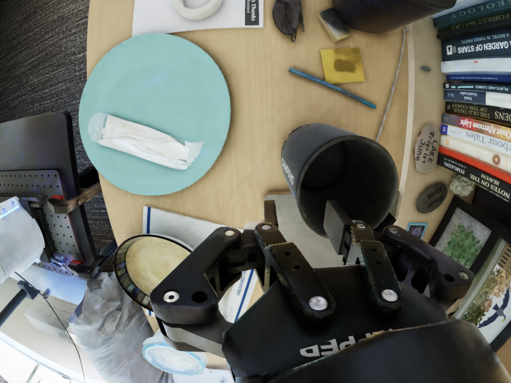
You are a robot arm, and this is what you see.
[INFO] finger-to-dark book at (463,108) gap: 14.3 in
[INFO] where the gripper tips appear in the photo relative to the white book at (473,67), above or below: below
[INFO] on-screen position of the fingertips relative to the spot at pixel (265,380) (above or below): above
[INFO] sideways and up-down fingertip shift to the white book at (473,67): 11.8 in right and 6.8 in up
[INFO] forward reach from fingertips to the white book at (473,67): 4.5 in
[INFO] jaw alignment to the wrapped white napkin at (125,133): 9.4 in left and 1.6 in up
